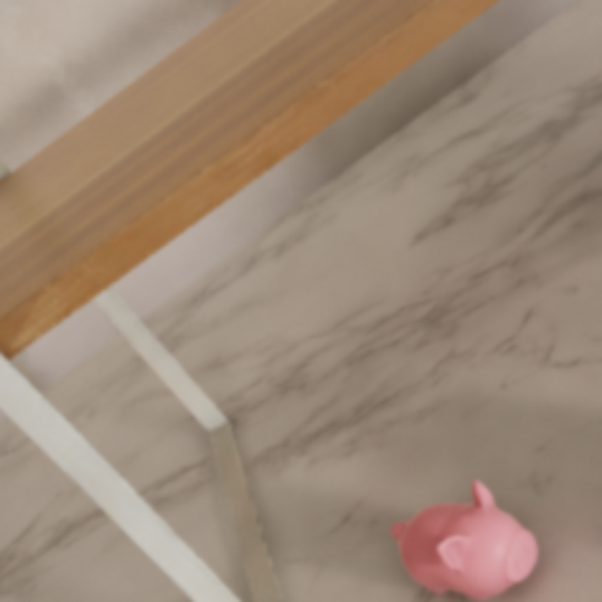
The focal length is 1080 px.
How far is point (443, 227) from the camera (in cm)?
59.0
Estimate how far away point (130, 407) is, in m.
0.648
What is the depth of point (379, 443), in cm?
47.0
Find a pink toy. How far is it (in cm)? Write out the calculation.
Pixel: (463, 539)
Endpoints: (414, 576), (516, 520)
Size in pixels = sqrt((516 - 414)^2 + (576 - 520)^2) = 116 px
Actual size: about 4.1 cm
Depth = focal length * actual size / size in pixels = 1080 * 4.1 / 116 = 38.2 cm
